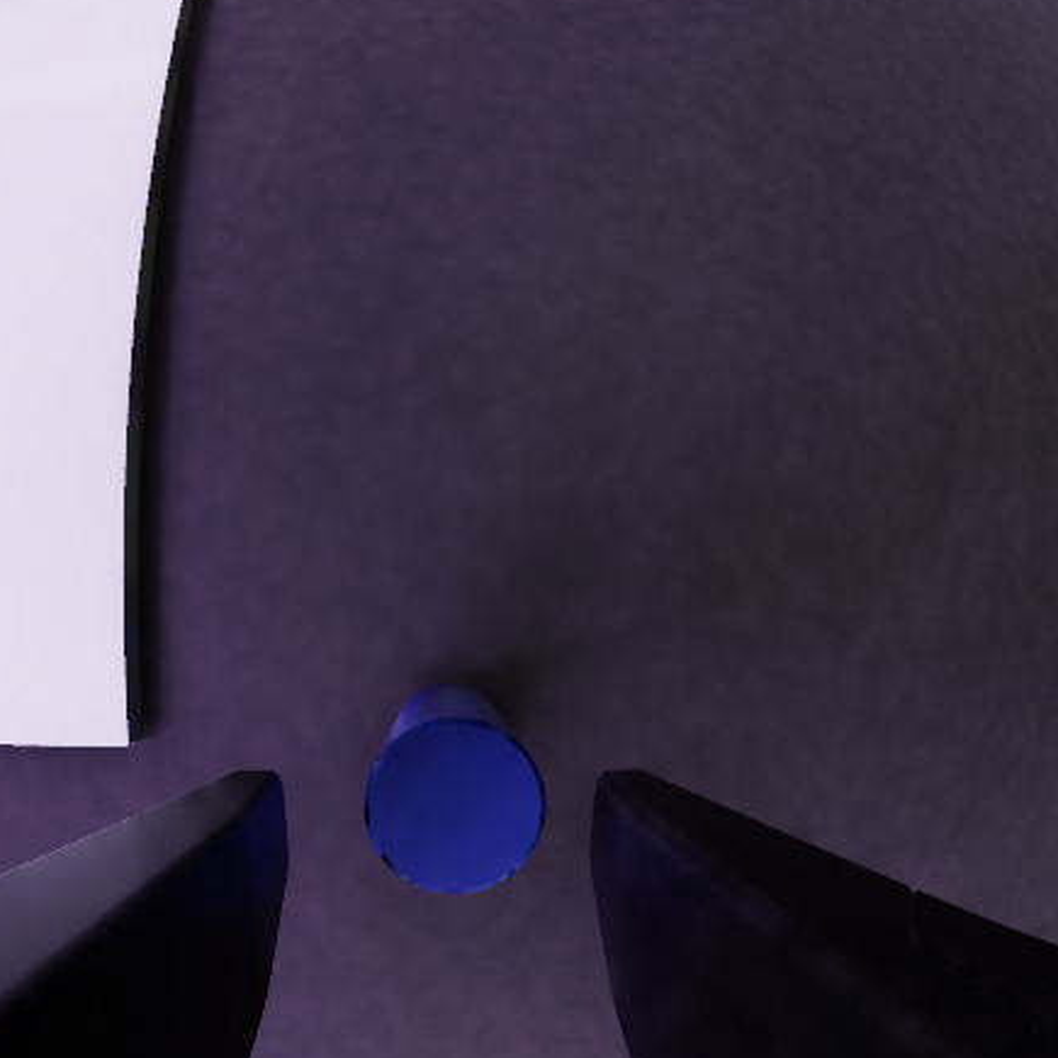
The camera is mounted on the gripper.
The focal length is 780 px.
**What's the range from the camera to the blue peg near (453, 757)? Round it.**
Approximately 0.07 meters.

